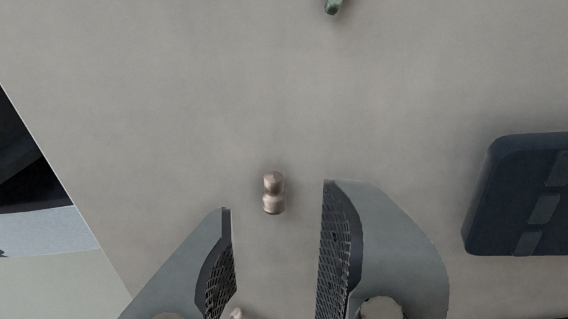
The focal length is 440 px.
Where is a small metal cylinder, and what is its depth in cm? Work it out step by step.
Position in the image: (273, 198)
Opposite edges: (272, 170), (274, 215)
Apparent size = √((274 − 272)² + (215 − 170)²) = 45 px
Physical size ≈ 1.5 cm
Depth = focal length × physical size ÷ apparent size = 440 × 1.5 ÷ 45 = 14.7 cm
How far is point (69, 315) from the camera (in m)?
1.545
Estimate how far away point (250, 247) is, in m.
0.167
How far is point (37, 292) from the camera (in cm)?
145.9
